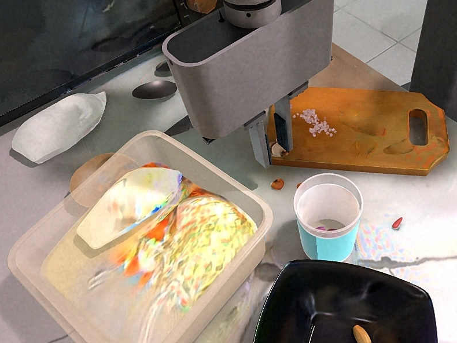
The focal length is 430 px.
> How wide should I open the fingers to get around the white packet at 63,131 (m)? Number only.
0.065
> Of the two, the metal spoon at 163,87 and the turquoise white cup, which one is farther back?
metal spoon
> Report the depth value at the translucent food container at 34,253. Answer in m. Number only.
0.430
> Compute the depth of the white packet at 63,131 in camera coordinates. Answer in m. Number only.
0.570
